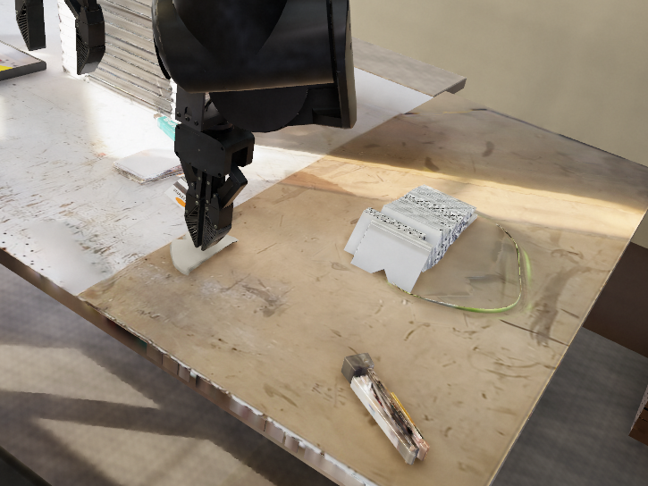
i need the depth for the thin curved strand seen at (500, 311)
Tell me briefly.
The depth is 945 mm.

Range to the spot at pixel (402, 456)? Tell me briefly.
Depth: 712 mm.

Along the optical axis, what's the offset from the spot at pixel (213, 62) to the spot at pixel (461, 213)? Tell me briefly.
602 mm more distance.

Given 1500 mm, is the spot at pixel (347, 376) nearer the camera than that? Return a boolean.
true

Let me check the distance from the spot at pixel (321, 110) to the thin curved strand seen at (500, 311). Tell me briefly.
roughly 489 mm

